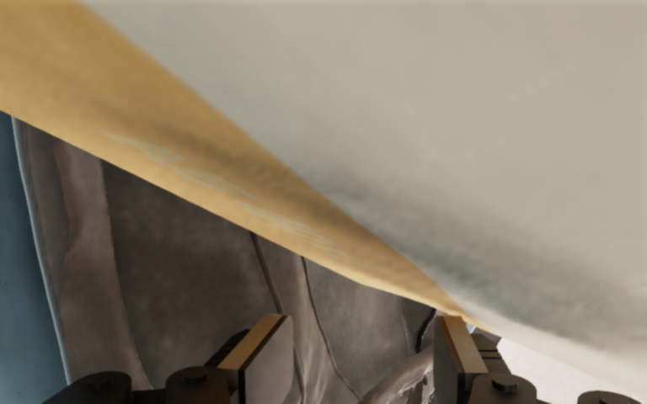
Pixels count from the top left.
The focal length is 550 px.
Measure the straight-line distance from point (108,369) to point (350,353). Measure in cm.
14.9 centimeters
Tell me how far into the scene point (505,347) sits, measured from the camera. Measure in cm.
48.4 centimeters
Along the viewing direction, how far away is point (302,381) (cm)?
18.2 centimeters
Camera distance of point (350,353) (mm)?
261 millimeters
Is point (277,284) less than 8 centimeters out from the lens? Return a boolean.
False
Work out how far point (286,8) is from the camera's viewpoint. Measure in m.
0.025 meters
